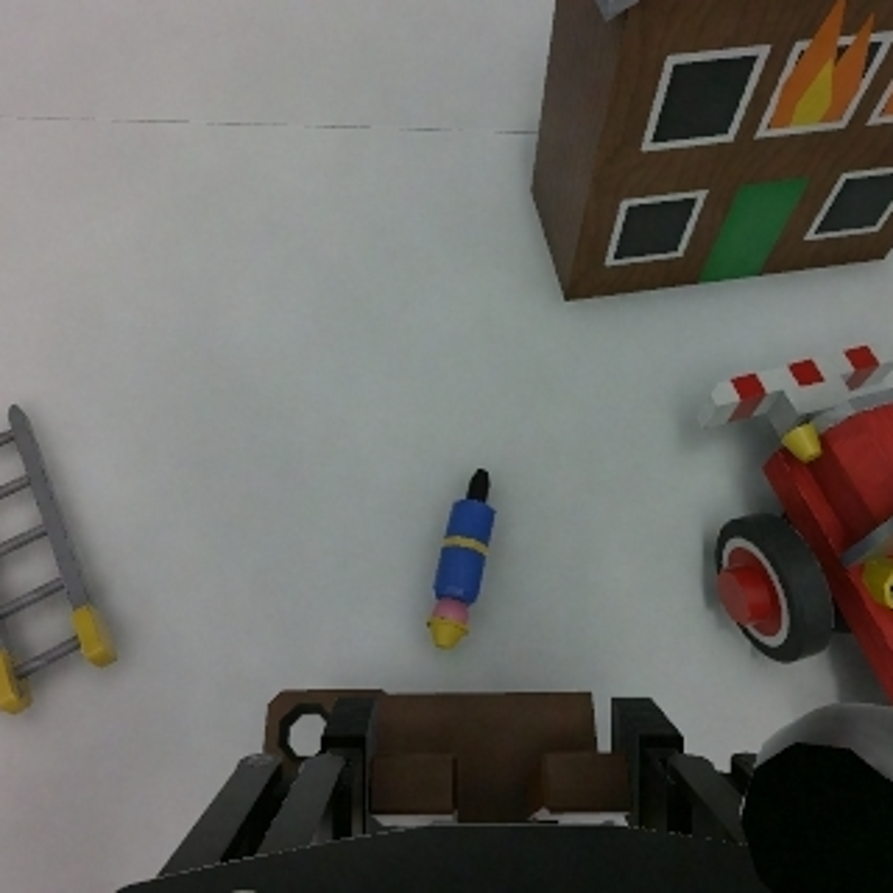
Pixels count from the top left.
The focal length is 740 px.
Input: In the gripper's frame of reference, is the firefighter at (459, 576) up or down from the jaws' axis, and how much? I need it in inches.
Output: up: 0.5
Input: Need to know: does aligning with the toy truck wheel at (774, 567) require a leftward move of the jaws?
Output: nope
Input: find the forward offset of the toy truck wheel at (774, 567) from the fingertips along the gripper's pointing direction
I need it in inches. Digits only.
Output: 3.4
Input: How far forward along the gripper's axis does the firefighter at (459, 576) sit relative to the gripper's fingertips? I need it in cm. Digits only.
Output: 11.4
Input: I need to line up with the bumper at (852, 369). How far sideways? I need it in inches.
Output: right: 5.3
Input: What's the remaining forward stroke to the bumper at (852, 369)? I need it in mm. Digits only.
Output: 120
